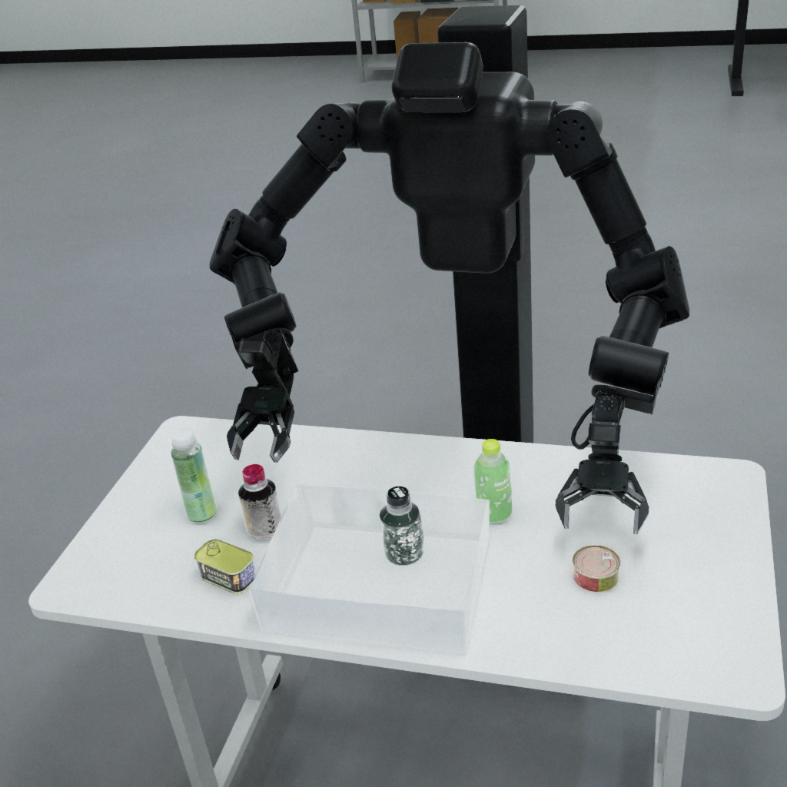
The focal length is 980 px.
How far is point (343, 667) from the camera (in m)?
2.483
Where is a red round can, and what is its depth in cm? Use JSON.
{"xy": [592, 573], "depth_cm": 154.0}
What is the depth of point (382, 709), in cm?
236.0
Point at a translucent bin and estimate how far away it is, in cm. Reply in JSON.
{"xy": [353, 595], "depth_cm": 158.3}
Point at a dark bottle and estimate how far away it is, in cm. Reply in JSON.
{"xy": [408, 542], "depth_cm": 159.9}
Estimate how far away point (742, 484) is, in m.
1.733
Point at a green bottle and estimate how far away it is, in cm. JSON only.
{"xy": [488, 479], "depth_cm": 164.9}
